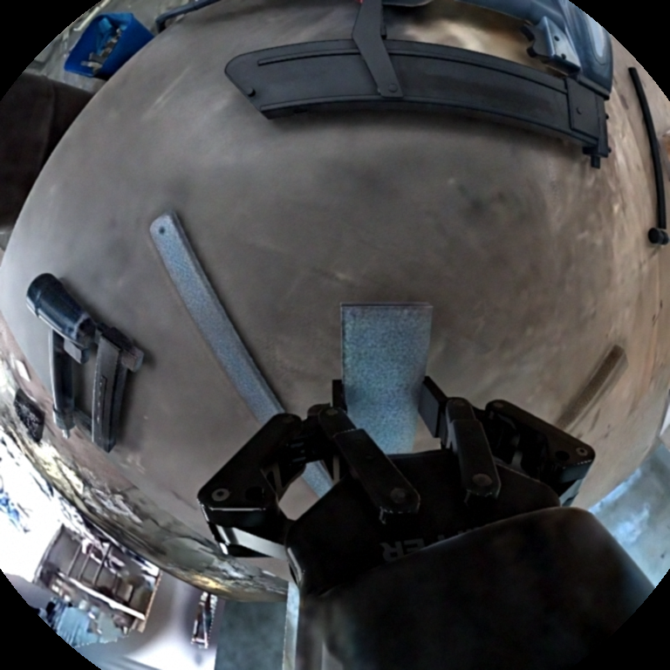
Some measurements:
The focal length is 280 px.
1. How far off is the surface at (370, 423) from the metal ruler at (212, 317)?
around 15.8 centimetres
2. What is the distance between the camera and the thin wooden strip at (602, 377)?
around 24.7 centimetres
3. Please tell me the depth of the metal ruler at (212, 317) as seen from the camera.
around 22.8 centimetres
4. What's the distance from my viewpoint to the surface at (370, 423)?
around 16.4 centimetres
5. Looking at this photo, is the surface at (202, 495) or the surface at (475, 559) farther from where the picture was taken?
the surface at (202, 495)
